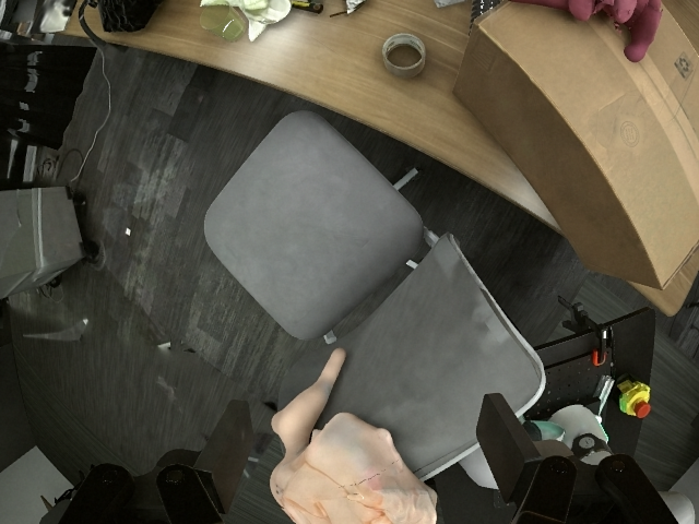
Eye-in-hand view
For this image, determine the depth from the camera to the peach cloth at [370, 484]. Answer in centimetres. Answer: 32.4 centimetres or so.
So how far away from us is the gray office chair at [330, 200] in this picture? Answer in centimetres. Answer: Its depth is about 79.0 centimetres.
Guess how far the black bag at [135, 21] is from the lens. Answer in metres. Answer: Depth: 0.578 metres.
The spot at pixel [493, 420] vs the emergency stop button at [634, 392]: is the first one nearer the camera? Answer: yes
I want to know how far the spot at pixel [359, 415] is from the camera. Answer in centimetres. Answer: Maybe 44.0 centimetres.
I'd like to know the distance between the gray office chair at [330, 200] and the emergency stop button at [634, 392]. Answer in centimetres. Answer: Close to 85.8 centimetres.
